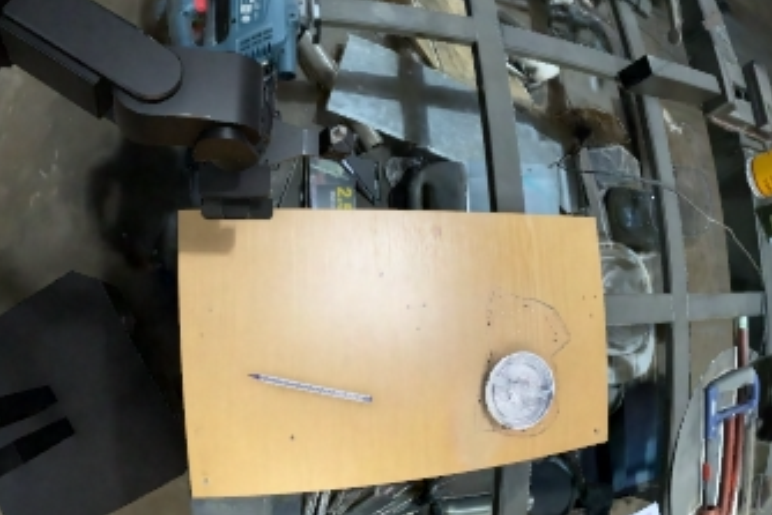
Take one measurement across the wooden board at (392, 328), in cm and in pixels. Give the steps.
Actual size ≈ 33.6 cm
Endpoints: (388, 210), (398, 482)
Size in the image = √((398 − 388)² + (482 − 210)²) = 272 px
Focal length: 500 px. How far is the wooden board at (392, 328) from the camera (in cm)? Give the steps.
Distance = focal length × actual size ÷ size in the image = 500 × 33.6 ÷ 272 = 61.8 cm
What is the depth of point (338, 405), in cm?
56.7
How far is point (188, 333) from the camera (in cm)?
54.6
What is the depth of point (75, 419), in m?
1.14
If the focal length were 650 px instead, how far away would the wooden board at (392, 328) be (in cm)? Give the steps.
Distance = focal length × actual size ÷ size in the image = 650 × 33.6 ÷ 272 = 80.3 cm
